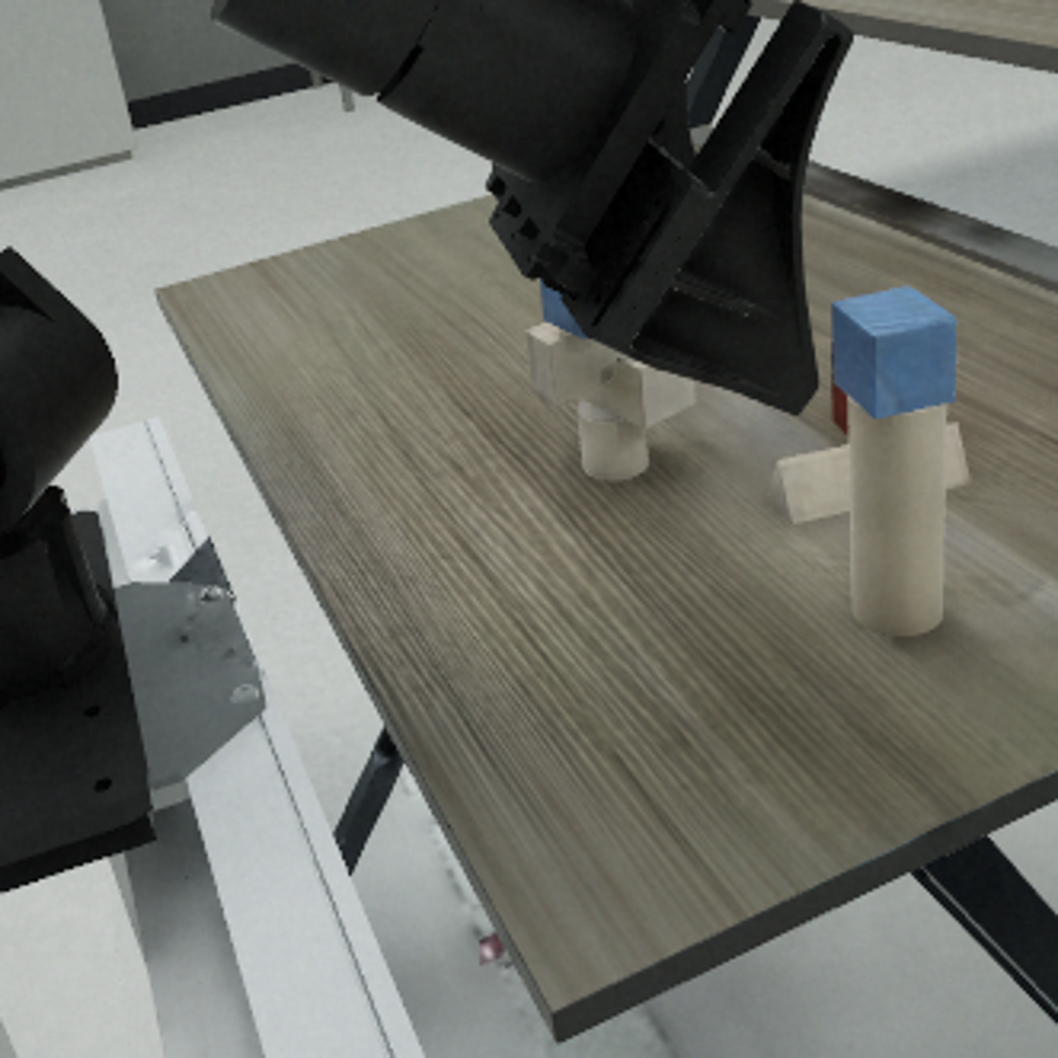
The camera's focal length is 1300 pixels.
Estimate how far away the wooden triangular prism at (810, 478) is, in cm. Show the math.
True span ≈ 2.6 cm
Edges: (805, 454), (818, 517)
Span in pixels = √((818 − 805)² + (517 − 454)²) = 64 px
Depth = focal length × true span / span in pixels = 1300 × 2.6 / 64 = 52.8 cm
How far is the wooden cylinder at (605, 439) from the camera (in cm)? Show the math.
True span ≈ 2.7 cm
Edges: (582, 439), (645, 439)
Span in pixels = 645 − 582 = 63 px
Depth = focal length × true span / span in pixels = 1300 × 2.7 / 63 = 55.7 cm
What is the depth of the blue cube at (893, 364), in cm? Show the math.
True span ≈ 4.2 cm
Edges: (893, 288), (893, 415)
Span in pixels = 415 − 288 = 127 px
Depth = focal length × true span / span in pixels = 1300 × 4.2 / 127 = 43.0 cm
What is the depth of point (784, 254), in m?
0.36
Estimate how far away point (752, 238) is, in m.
0.36
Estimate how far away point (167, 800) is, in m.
0.46
